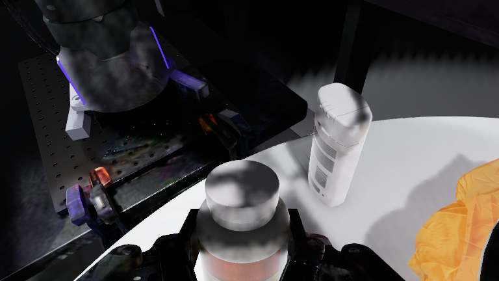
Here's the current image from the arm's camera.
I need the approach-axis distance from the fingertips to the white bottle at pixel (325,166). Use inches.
2.3 inches.

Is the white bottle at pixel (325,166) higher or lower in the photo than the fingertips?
Higher.

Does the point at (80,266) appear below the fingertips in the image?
Yes.

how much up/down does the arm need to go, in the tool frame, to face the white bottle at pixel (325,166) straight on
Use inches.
Up: 0.7 inches.

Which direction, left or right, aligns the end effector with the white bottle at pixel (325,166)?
Right.

